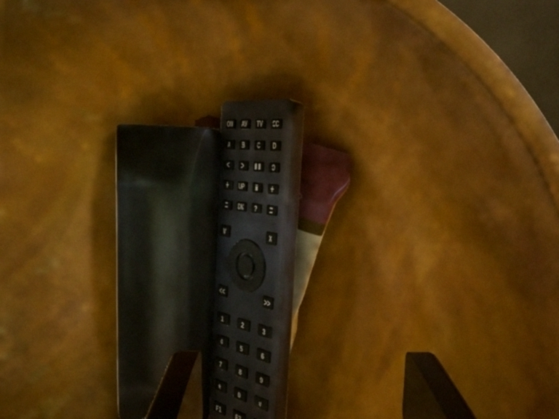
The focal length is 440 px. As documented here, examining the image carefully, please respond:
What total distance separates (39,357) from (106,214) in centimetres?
8.6

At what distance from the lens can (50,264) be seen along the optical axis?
0.250 metres

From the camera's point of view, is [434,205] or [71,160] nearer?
[434,205]

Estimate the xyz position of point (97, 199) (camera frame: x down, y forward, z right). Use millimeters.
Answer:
(-6, 257, -105)

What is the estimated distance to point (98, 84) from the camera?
0.214m

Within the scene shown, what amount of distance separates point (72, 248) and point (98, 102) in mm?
89

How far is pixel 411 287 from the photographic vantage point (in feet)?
0.756

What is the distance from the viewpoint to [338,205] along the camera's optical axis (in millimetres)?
254

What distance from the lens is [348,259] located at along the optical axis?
10.09 inches

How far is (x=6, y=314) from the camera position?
9.17 inches

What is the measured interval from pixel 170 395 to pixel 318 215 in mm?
136

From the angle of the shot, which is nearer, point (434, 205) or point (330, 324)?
point (434, 205)

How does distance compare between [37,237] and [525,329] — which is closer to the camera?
[525,329]

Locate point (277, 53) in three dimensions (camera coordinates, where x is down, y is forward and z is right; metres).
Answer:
(-0.071, 0.200, -0.001)

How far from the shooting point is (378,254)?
0.245 m

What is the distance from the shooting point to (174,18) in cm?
18.6

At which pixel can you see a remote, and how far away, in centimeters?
[244,318], 22.1 centimeters

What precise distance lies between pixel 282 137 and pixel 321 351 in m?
0.134
